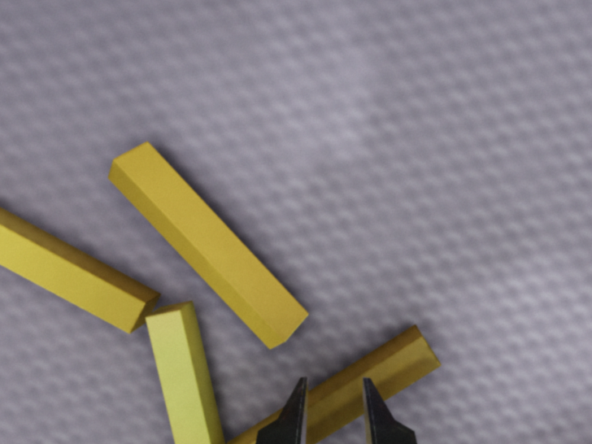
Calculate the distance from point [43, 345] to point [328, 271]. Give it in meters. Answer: 0.132
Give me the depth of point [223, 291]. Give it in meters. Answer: 0.192
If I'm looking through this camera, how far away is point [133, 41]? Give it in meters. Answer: 0.205
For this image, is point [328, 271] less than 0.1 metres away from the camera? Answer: No
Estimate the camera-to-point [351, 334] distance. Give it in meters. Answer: 0.205
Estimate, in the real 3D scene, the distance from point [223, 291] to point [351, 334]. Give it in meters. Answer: 0.060
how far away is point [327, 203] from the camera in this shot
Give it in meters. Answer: 0.203
